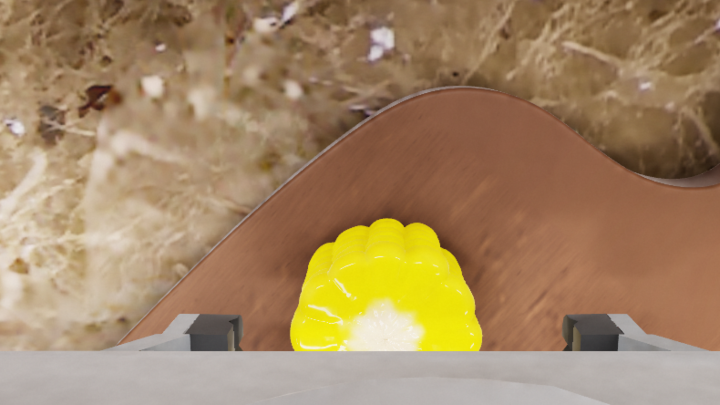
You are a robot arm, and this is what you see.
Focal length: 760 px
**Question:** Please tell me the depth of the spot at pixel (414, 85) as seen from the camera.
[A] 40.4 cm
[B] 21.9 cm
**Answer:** B

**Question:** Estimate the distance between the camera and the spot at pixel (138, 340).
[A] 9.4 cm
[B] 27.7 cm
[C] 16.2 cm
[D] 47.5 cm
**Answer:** C

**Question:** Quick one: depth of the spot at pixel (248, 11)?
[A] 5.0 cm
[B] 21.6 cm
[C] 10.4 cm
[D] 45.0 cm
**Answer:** B

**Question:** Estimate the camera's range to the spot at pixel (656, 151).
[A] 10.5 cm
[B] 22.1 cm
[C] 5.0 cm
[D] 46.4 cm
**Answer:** B

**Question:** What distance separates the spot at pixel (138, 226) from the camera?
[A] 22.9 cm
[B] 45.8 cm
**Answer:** A

